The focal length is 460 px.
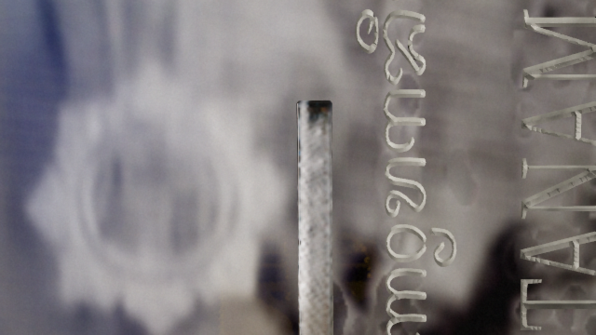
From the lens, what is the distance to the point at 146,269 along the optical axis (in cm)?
10.3

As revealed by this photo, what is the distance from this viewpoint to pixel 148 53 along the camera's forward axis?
0.100 m

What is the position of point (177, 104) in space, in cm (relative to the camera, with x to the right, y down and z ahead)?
(-2.7, -1.4, 10.0)

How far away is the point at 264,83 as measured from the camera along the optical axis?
10.0 cm

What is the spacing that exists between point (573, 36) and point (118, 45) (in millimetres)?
98

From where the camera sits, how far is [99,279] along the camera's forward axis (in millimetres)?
103

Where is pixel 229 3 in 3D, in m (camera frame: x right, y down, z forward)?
(-0.015, -0.036, 0.099)

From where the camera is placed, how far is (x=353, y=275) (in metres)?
0.102

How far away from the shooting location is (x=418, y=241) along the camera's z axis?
101mm

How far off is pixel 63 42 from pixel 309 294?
0.076 m

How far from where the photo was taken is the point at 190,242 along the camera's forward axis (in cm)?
10.2

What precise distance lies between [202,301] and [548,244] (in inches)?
3.07

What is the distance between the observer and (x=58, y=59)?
0.329 ft

